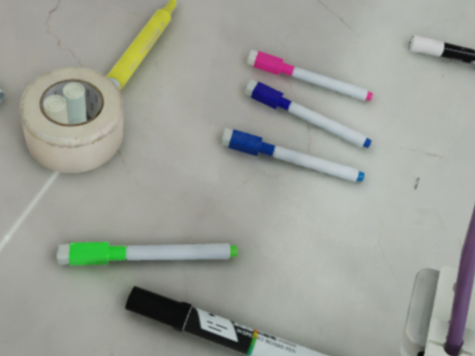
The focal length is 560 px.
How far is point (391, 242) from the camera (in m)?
0.419
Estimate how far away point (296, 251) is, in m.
0.400
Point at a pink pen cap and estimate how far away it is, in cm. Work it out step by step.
Position in the image: (263, 58)
Opposite edges: (248, 56), (292, 71)
Apparent size = √((292 − 248)² + (71 − 56)²) = 46 px
Real size ≈ 4.1 cm
Distance = focal length × real size / apparent size = 560 × 4.1 / 46 = 49.9 cm
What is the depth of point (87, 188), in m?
0.399
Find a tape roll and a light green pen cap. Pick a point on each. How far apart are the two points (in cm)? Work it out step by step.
Tape roll: at (79, 140), depth ≈ 37.8 cm
Light green pen cap: at (78, 254), depth ≈ 35.5 cm
Offset in the image plane ≈ 7.1 cm
Depth offset = 37.8 − 35.5 = 2.3 cm
Total distance = √(offset in the image plane² + depth offset²) = √(7.1² + 2.3²) = 7.5 cm
